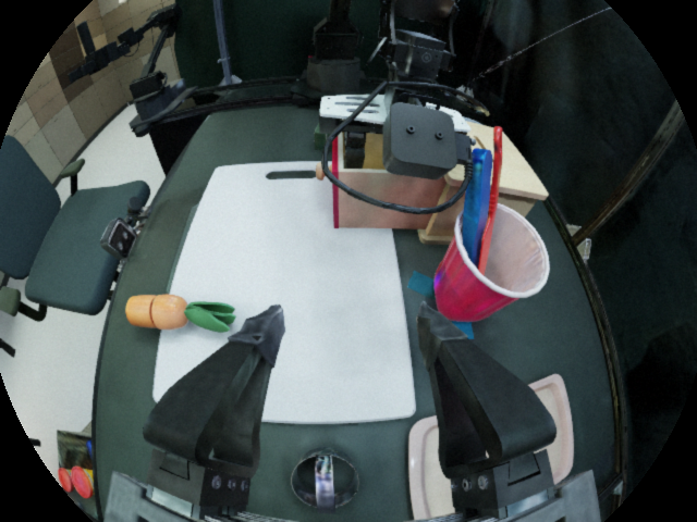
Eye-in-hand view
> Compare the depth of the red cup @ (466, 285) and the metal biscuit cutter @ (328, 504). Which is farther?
Of the red cup @ (466, 285) and the metal biscuit cutter @ (328, 504), the one farther from the camera is the red cup.
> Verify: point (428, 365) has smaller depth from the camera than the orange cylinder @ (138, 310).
Yes.
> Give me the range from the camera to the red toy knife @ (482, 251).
Along the camera's viewing axis, the red toy knife @ (482, 251) is 19.9 cm out.
